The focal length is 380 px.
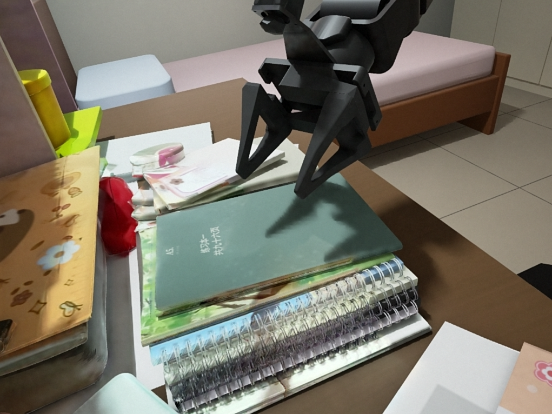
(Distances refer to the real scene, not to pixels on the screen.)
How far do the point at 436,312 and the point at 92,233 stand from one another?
1.049 feet

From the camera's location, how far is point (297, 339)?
29.3 cm

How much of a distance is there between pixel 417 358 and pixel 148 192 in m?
0.361

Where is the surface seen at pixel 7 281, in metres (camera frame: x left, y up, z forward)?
(0.229, -0.064, 0.324)

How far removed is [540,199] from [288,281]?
5.501 feet

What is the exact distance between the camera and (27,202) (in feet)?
1.430

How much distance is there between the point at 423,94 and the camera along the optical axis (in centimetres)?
182.0

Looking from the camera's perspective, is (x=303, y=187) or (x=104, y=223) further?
(x=104, y=223)

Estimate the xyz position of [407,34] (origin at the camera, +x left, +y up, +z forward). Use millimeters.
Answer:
(-134, 176, 388)

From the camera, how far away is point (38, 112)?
21.31 inches

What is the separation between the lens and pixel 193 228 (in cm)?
37.7

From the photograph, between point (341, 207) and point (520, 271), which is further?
point (520, 271)

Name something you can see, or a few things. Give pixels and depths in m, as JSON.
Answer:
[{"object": "dark green notebook", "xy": [210, 247], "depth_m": 0.348}, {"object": "blue spiral notebook", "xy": [165, 353], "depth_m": 0.272}, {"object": "green patterned notebook", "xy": [173, 326], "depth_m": 0.286}]

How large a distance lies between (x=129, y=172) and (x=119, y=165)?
0.037 meters

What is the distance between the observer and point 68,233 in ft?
1.198

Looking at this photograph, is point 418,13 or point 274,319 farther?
point 418,13

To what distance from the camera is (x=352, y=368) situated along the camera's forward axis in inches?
11.73

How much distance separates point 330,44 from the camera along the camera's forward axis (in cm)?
31.3
